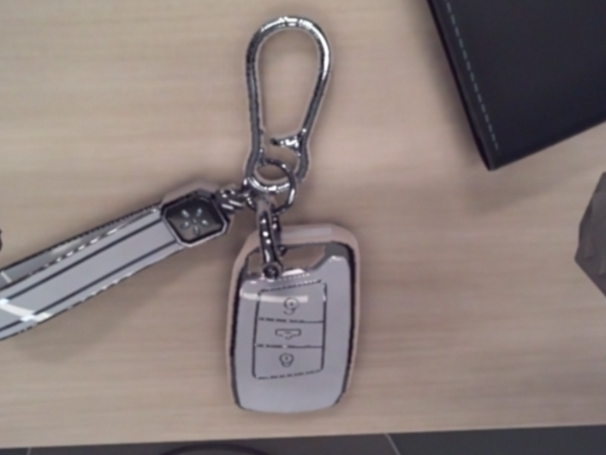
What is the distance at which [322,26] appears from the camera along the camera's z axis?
4.90 inches

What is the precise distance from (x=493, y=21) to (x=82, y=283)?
0.416 feet

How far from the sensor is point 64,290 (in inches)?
5.87

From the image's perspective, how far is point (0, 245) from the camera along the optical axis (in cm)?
7.6

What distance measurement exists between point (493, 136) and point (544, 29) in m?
0.026

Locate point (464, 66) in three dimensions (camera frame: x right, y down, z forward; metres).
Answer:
(0.037, -0.037, 0.117)

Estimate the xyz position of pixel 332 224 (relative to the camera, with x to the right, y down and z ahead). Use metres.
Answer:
(0.009, -0.001, 0.153)

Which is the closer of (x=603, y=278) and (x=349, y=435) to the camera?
(x=603, y=278)

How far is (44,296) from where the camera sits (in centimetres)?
14.8

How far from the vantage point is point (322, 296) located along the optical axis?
15.2 cm

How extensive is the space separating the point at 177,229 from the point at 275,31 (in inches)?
2.35

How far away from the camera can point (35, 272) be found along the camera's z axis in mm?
145

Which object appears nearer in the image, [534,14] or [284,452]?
[534,14]

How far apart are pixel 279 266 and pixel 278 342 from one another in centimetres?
3.4

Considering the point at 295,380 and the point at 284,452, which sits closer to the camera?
the point at 295,380

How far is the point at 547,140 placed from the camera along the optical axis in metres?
0.126

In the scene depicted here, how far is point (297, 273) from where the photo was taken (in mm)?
149

